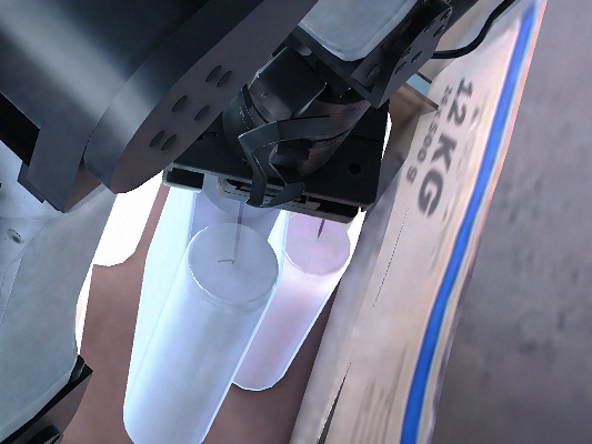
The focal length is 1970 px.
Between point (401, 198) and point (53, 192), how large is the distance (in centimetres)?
75.4

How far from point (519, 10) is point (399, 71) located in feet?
1.796

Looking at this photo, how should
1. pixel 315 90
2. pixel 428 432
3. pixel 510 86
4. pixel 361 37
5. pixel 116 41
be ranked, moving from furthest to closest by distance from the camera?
pixel 510 86 → pixel 428 432 → pixel 315 90 → pixel 361 37 → pixel 116 41

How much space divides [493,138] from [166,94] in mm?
749

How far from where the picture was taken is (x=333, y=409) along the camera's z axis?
1185 mm

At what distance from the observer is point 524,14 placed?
129.7 cm

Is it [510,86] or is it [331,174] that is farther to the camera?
[510,86]

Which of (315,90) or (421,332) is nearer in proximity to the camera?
(315,90)

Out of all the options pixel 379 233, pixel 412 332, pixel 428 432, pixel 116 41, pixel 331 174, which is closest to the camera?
pixel 116 41

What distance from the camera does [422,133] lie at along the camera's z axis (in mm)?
1315

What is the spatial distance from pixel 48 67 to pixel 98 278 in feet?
3.011

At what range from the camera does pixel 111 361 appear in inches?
55.07

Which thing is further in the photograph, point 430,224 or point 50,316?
point 430,224

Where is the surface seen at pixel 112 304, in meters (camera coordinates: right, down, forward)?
(-0.132, 0.060, 1.419)

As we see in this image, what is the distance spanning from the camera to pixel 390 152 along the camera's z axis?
1.384 metres

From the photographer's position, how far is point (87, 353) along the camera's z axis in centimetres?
139.7

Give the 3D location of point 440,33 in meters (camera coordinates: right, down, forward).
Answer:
(0.058, -0.076, 0.791)

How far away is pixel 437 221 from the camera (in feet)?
4.044

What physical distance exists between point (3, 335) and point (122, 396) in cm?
74.1

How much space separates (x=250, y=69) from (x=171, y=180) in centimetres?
37.7

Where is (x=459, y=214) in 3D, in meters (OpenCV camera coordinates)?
(0.101, -0.004, 1.214)

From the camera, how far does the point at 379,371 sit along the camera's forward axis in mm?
1168

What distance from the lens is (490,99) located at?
1270mm
